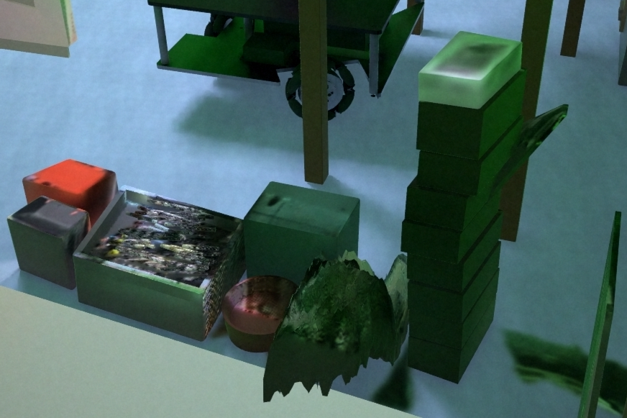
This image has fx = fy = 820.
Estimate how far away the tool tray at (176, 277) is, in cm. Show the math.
True span ≈ 25.0 cm
Edge pixels: (140, 322), (179, 200)
Apparent span = √((179 − 140)² + (322 − 200)²) = 128 px
Depth = focal length × true span / apparent span = 820 × 25.0 / 128 = 160.2 cm
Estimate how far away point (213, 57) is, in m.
2.039
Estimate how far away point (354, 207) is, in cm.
154.7
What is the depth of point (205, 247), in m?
1.525
